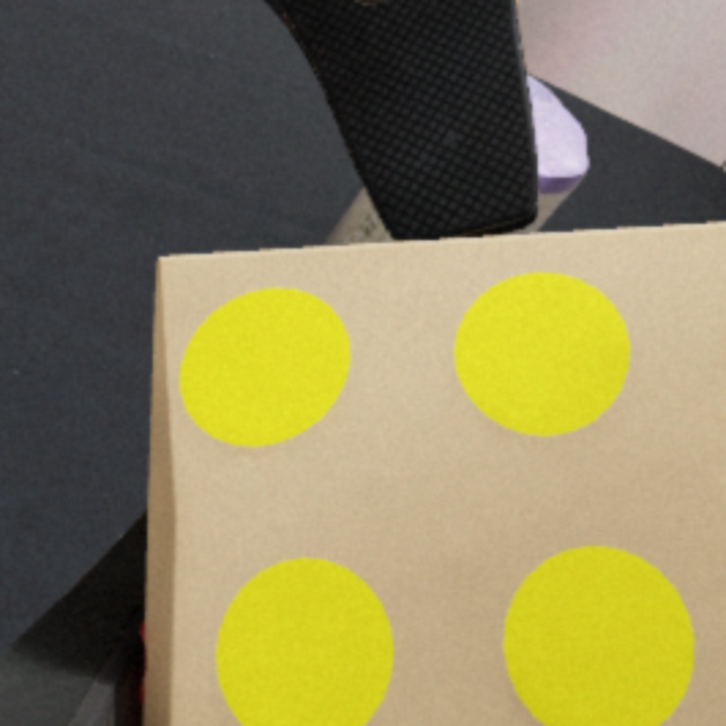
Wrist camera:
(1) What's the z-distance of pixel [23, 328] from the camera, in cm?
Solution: 43.3
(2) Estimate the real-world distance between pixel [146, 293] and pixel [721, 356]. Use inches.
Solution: 15.8
